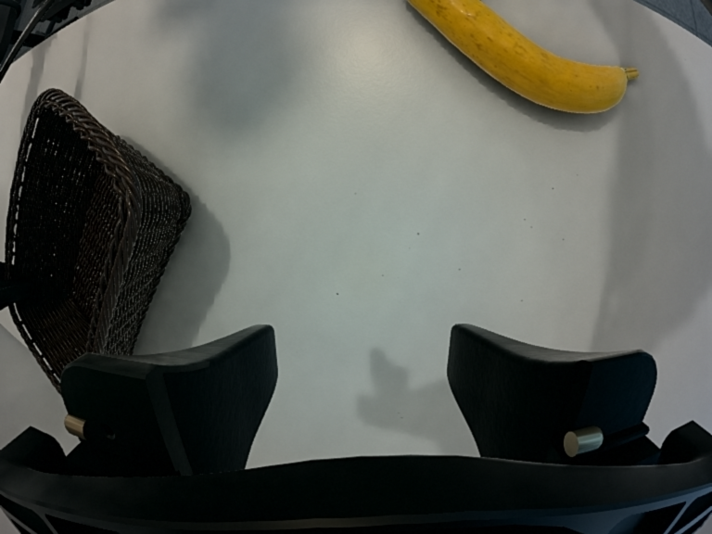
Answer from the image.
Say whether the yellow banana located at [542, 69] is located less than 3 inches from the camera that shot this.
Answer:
no
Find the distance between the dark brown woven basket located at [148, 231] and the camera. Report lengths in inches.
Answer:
It's 7.7 inches away.
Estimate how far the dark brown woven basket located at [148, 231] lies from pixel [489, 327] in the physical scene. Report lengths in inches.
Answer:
10.0 inches or so.
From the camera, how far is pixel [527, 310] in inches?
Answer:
Maybe 8.7 inches.
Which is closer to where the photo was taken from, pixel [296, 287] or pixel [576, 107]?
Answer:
That's pixel [576, 107].
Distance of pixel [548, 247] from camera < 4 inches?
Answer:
no
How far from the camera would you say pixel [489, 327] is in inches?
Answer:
The camera is 9.0 inches from pixel [489, 327].
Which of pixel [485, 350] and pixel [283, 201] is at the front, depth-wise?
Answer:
Pixel [485, 350] is the nearer one.
